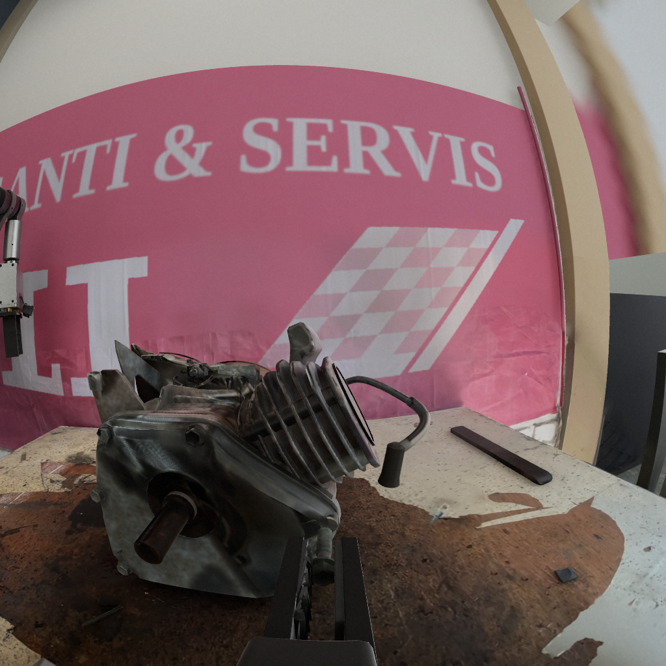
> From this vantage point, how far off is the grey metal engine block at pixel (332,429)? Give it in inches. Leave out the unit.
8.5
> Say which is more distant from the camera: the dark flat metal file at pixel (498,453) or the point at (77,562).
dark flat metal file at pixel (498,453)
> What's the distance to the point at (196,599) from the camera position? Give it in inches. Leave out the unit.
7.6
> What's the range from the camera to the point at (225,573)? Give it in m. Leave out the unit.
0.190
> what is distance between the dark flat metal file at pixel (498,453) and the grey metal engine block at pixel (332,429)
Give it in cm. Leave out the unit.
37.3
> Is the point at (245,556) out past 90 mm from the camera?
Yes
